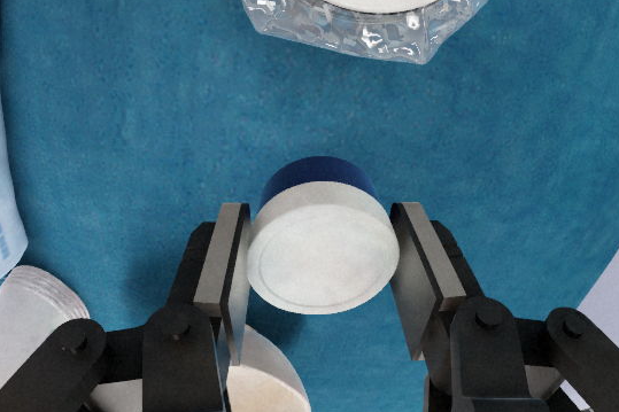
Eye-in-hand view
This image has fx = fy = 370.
> Would you need to slide right to line up with point (601, 103)? Answer in JSON.
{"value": true}
> Say the move that gets the fingers lined up with the white paper cup @ (13, 311). Use inches. A rough figure will do. Answer in JSON. Use signs: + is right and down.
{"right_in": -7, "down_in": 4}
> How far is point (1, 70) from the end of the gripper fingers, in inches? A rough figure will do. Answer in JSON.
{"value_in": 7}
> If I want the jaws centered on point (601, 103) vertically in the wrist view, how far up or down do I go, in inches? A rough figure will do. Answer in JSON. Positive means down.
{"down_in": -1}
